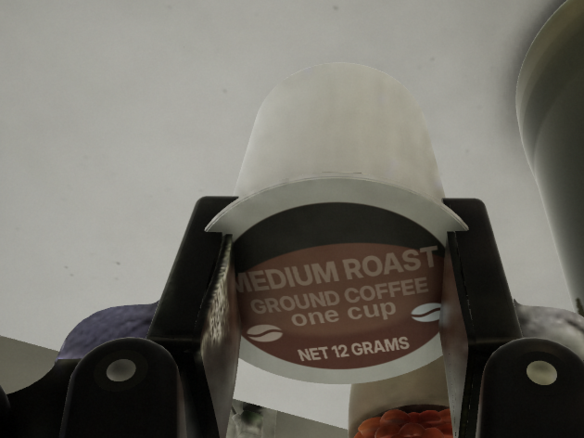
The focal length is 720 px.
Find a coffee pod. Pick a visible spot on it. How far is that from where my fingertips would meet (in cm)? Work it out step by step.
Where the fingertips would meet: pixel (339, 237), depth: about 12.7 cm
Coffee pod: pixel (356, 189), depth: about 10.5 cm
Ahead = object depth - fingertip depth = 10.5 - 12.7 = -2.2 cm
Right of the fingertips: about 0.3 cm
Down from the fingertips: about -0.8 cm
Total distance = sqrt(ahead^2 + right^2 + down^2) = sqrt((-2.2)^2 + 0.3^2 + (-0.8)^2) = 2.4 cm
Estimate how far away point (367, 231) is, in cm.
11.0
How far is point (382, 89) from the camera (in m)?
0.14
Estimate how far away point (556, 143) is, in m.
0.20
